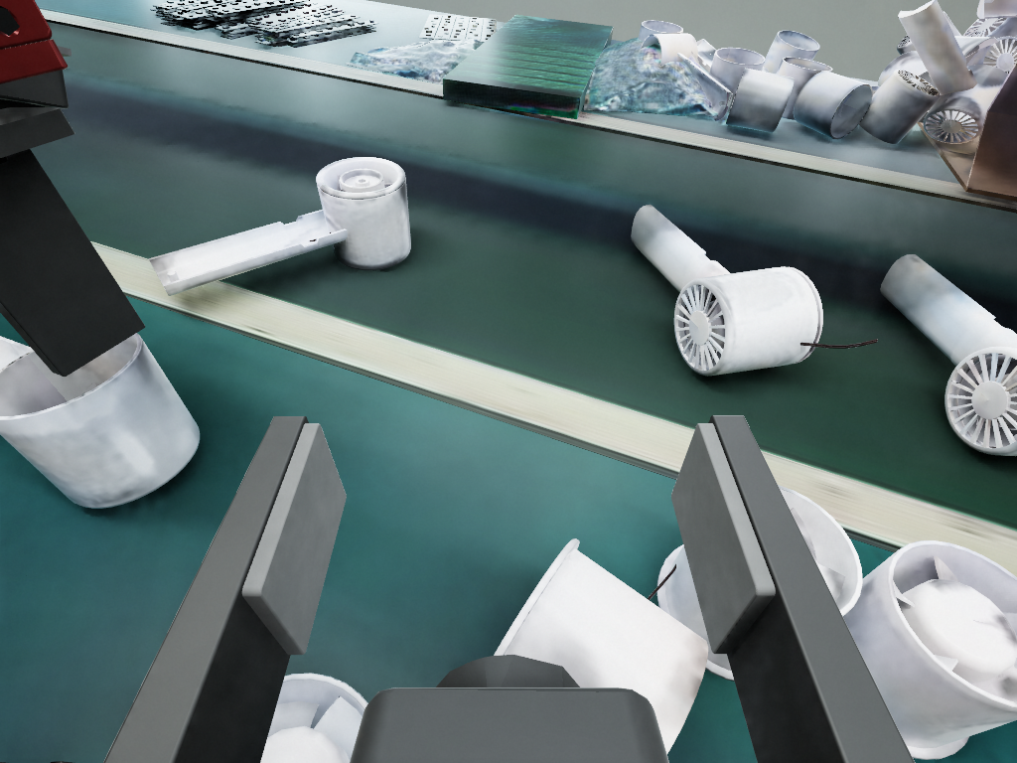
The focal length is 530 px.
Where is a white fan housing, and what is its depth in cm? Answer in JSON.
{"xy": [756, 324], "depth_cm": 27.5}
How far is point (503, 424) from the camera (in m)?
0.274
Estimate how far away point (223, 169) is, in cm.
46.6
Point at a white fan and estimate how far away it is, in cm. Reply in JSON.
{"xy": [376, 220], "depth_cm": 34.1}
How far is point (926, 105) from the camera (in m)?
0.560
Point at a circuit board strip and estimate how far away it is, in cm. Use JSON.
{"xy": [322, 8], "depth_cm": 80.9}
